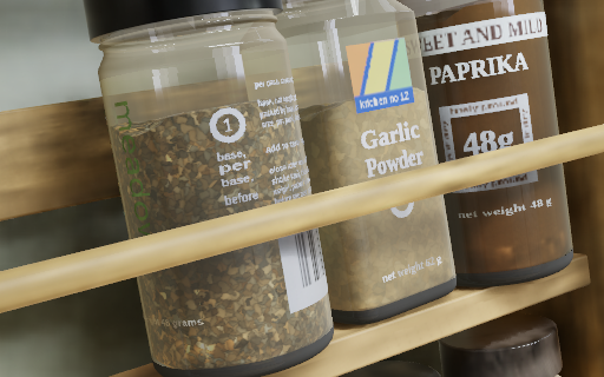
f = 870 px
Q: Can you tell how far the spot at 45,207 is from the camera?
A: 252 millimetres
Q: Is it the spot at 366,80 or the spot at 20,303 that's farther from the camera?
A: The spot at 366,80
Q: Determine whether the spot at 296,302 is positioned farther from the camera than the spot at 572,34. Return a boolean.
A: False
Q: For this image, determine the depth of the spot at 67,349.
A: 265 millimetres
